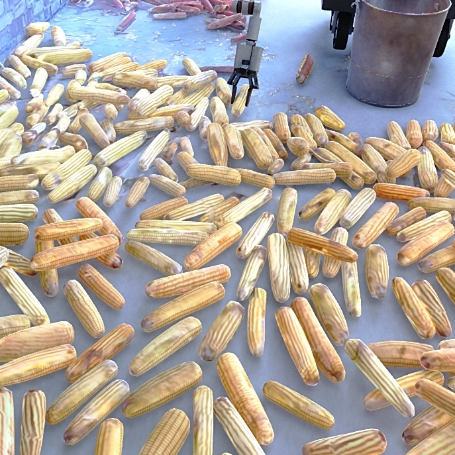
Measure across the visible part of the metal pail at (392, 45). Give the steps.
Real size ≈ 26.7 cm
Endpoints: (352, 37), (433, 54)
Apparent size = √((433 − 352)² + (54 − 37)²) = 83 px
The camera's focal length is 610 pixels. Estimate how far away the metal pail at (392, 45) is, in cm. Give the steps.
Distance = focal length × real size / apparent size = 610 × 26.7 / 83 = 196.2 cm
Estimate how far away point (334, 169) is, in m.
1.735
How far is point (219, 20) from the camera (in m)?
2.693
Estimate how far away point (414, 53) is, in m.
1.992
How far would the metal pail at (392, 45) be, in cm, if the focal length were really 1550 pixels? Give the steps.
Distance = focal length × real size / apparent size = 1550 × 26.7 / 83 = 498.6 cm
